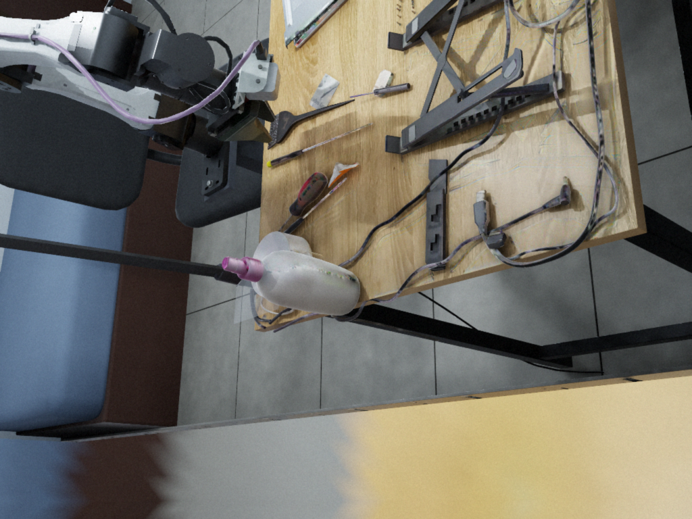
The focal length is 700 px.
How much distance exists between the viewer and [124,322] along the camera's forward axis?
2.57m

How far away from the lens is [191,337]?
8.801ft

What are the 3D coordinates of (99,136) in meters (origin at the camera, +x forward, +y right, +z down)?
(1.894, -0.671, -0.334)

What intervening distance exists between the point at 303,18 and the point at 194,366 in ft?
5.83

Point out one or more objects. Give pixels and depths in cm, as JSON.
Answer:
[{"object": "spray bottle", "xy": [334, 285], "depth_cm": 85.7}, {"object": "black laptop stand", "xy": [459, 112], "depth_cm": 77.0}, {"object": "black notched plastic bar", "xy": [434, 250], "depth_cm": 81.2}]

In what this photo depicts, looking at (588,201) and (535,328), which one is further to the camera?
(535,328)

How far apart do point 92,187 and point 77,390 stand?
2.897ft

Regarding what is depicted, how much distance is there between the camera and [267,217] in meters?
1.09

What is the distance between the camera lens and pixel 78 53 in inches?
32.92

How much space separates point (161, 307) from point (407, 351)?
1.22m

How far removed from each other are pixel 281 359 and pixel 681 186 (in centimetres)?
130.2

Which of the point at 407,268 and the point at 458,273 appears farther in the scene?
the point at 407,268

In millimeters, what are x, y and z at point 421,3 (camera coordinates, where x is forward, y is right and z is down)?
(933, 101, -343)

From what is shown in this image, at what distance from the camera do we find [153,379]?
2.60 metres

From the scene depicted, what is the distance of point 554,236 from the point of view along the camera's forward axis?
699 mm

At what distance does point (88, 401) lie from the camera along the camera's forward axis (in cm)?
242.4

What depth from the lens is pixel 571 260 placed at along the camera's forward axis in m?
1.53

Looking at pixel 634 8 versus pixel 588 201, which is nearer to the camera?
pixel 588 201
